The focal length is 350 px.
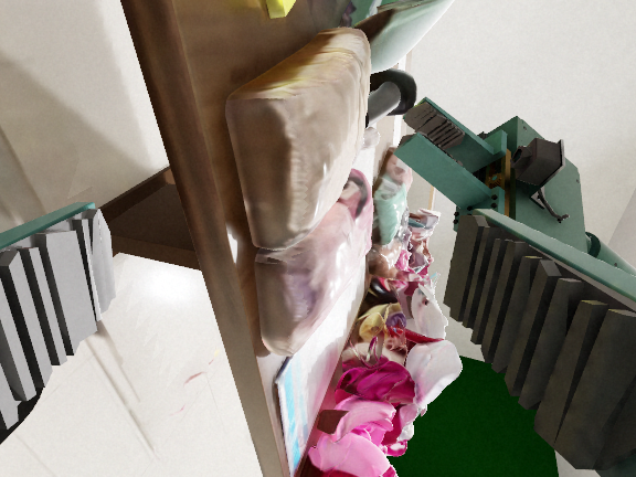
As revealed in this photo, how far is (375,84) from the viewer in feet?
1.571

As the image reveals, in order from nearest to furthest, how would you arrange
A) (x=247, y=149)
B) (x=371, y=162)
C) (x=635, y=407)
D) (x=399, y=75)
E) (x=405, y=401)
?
1. (x=635, y=407)
2. (x=247, y=149)
3. (x=399, y=75)
4. (x=371, y=162)
5. (x=405, y=401)

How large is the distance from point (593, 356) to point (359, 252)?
0.313 metres

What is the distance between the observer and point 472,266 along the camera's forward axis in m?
0.077

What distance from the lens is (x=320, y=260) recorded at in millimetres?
287

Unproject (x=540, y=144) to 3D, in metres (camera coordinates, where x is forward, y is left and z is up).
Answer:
(0.264, -0.155, 0.067)

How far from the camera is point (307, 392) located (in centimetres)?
47.1

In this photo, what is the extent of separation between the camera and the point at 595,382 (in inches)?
1.83

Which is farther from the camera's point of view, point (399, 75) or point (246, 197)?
point (399, 75)

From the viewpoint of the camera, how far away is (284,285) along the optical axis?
0.278m

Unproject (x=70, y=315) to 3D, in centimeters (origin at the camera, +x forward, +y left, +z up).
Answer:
(6.1, 4.7, -1.4)

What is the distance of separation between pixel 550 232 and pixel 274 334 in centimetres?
23.2

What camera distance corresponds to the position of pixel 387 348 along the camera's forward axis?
2.159ft

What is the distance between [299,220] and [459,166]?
125 millimetres

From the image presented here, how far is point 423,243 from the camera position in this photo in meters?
1.056

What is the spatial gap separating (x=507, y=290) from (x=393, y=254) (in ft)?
2.412

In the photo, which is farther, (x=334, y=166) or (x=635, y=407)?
(x=334, y=166)

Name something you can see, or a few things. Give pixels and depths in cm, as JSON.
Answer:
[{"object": "beige bagged garment", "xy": [290, 117], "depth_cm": 20.5}, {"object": "white bra", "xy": [441, 363], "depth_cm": 60.1}]
